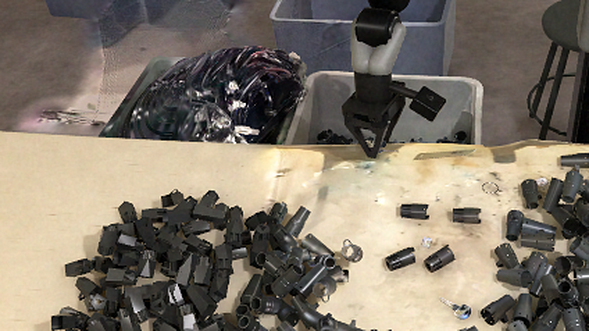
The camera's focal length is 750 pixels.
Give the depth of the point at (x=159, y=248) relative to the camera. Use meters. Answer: 1.133m.
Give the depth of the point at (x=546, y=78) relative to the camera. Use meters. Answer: 2.359m.
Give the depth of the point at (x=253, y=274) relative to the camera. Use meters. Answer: 1.083m.
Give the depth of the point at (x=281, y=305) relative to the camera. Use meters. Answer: 1.024m.
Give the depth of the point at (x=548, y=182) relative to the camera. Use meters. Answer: 1.168m.
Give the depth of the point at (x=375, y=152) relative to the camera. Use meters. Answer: 1.157m.
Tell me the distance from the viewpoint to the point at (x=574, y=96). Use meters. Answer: 1.764m.
